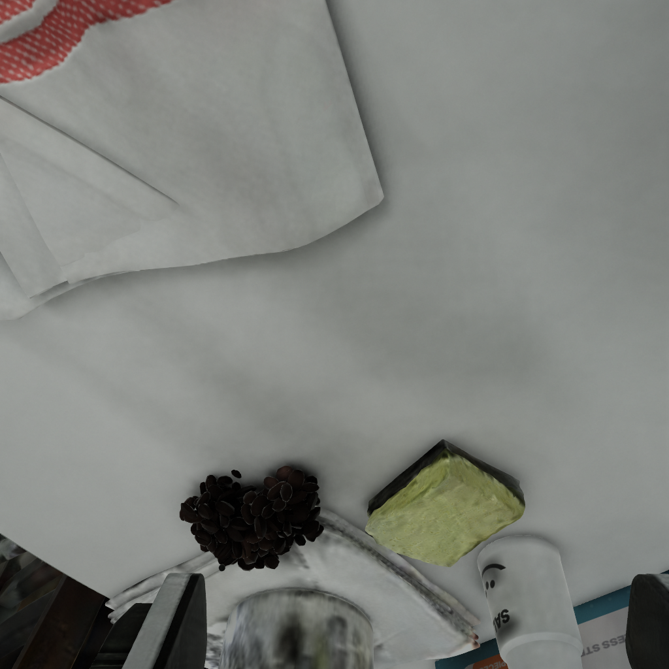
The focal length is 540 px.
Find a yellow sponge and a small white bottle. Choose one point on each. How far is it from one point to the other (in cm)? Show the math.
Yellow sponge: at (443, 502), depth ≈ 24.4 cm
Small white bottle: at (519, 626), depth ≈ 26.0 cm
Offset across the image ≈ 7.6 cm
Depth offset = 26.0 - 24.4 = 1.6 cm
Distance = sqrt(offset across the image^2 + depth offset^2) = sqrt(7.6^2 + 1.6^2) = 7.8 cm
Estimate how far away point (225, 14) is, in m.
0.14
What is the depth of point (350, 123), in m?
0.16
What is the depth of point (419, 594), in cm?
30.8
